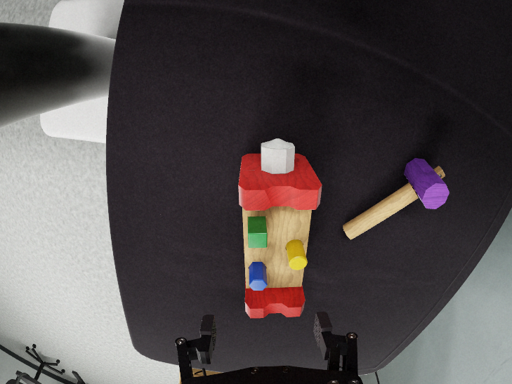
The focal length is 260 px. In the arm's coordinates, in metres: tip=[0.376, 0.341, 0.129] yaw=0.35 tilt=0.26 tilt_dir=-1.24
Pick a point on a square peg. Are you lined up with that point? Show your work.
Square peg: pixel (257, 224)
Spot straight below the gripper: (262, 254)
Gap right in the image ≈ -0.004 m
Gap up in the image ≈ 0.042 m
Image right, in the arm's axes = (cos(yaw), sin(yaw)) = (cos(0.35), sin(0.35)) = (0.939, 0.343)
Image up, in the arm's axes = (-sin(yaw), cos(yaw)) = (-0.343, 0.939)
Move = gap right × image right + gap up × image up = -0.004 × (0.939, 0.343) + 0.042 × (-0.343, 0.939) = (-0.018, 0.038) m
Target = tip + move = (0.376, 0.341) + (-0.018, 0.038) = (0.358, 0.379) m
Distance to move = √((-0.018)² + 0.038²) = 0.042 m
Lined up (within 0.02 m)? 0.042 ≥ 0.02, so no
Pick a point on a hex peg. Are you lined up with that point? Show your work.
Hex peg: pixel (260, 280)
Spot straight below the gripper: (262, 254)
Gap right in the image ≈ -0.002 m
Gap up in the image ≈ -0.009 m
Image right, in the arm's axes = (cos(yaw), sin(yaw)) = (cos(0.35), sin(0.35)) = (0.939, 0.343)
Image up, in the arm's axes = (-sin(yaw), cos(yaw)) = (-0.343, 0.939)
Move = gap right × image right + gap up × image up = -0.002 × (0.939, 0.343) + (-0.009) × (-0.343, 0.939) = (0.001, -0.009) m
Target = tip + move = (0.376, 0.341) + (0.001, -0.009) = (0.377, 0.332) m
Distance to move = √(0.001² + (-0.009)²) = 0.009 m
Lined up (within 0.02 m)? 0.009 < 0.02, so yes
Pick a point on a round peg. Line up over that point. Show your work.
Round peg: pixel (293, 257)
Spot straight below the gripper: (262, 254)
Gap right in the image ≈ 0.026 m
Gap up in the image ≈ 0.016 m
Image right, in the arm's axes = (cos(yaw), sin(yaw)) = (cos(0.35), sin(0.35)) = (0.939, 0.343)
Image up, in the arm's axes = (-sin(yaw), cos(yaw)) = (-0.343, 0.939)
Move = gap right × image right + gap up × image up = 0.026 × (0.939, 0.343) + 0.016 × (-0.343, 0.939) = (0.019, 0.024) m
Target = tip + move = (0.376, 0.341) + (0.019, 0.024) = (0.395, 0.365) m
Distance to move = √(0.019² + 0.024²) = 0.031 m
Lined up before moving (within 0.02 m)? 0.031 ≥ 0.02, so no
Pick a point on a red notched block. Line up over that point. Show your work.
Red notched block: pixel (305, 196)
Spot straight below the gripper: (262, 254)
Gap right in the image ≈ 0.030 m
Gap up in the image ≈ 0.073 m
Image right, in the arm's axes = (cos(yaw), sin(yaw)) = (cos(0.35), sin(0.35)) = (0.939, 0.343)
Image up, in the arm's axes = (-sin(yaw), cos(yaw)) = (-0.343, 0.939)
Move = gap right × image right + gap up × image up = 0.030 × (0.939, 0.343) + 0.073 × (-0.343, 0.939) = (0.003, 0.079) m
Target = tip + move = (0.376, 0.341) + (0.003, 0.079) = (0.379, 0.420) m
Distance to move = √(0.003² + 0.079²) = 0.079 m
Lined up before moving (within 0.02 m)? 0.079 ≥ 0.02, so no
